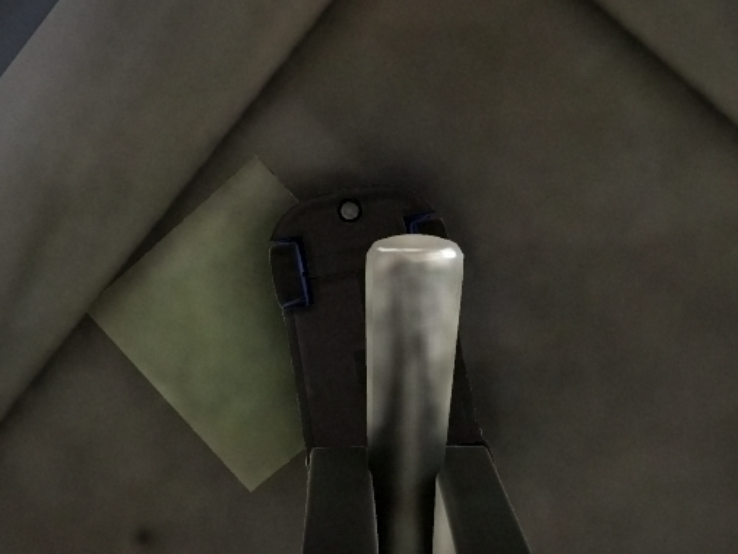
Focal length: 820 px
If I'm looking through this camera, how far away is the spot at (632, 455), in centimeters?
Roughly 17.2 cm.
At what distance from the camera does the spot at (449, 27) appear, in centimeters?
Roughly 16.0 cm.
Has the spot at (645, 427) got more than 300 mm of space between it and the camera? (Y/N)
N
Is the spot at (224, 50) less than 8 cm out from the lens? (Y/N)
N
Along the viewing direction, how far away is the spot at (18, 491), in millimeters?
The spot at (18, 491) sits about 184 mm away.
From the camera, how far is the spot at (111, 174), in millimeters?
The camera is 124 mm from the spot at (111, 174).
